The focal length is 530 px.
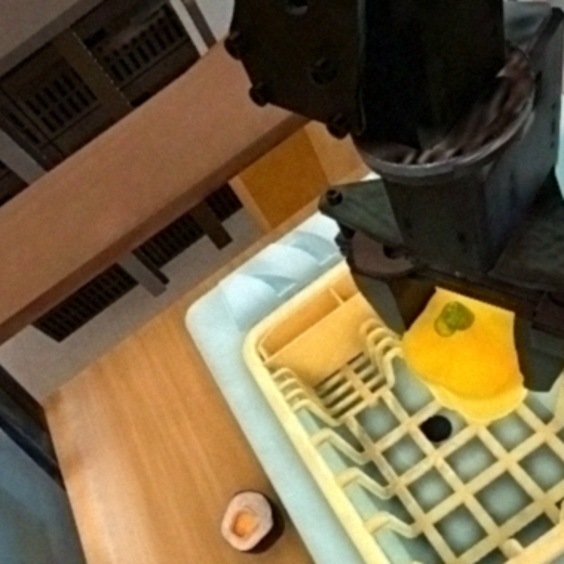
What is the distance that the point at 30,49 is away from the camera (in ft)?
3.73

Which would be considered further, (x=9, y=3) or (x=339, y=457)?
(x=9, y=3)

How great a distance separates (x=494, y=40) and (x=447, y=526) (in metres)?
0.23

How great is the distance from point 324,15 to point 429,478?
0.25 metres

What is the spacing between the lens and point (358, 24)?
86mm

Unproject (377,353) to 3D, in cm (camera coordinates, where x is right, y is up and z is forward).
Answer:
(5.3, -4.0, 28.5)

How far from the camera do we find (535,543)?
18.9cm

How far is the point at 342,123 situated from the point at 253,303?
214 millimetres

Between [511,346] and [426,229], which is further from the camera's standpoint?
[511,346]

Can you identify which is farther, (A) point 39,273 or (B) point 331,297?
(A) point 39,273

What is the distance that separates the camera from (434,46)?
96 millimetres

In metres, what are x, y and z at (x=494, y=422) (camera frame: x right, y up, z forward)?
(0.119, -0.078, 0.280)

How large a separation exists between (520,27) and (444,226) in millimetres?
46

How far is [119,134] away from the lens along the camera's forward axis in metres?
0.52

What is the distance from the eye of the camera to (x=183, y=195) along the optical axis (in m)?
0.43

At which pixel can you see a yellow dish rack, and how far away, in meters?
(288, 333), 0.308 meters

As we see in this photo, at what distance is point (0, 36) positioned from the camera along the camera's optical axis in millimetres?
1191

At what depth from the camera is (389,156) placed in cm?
11.6
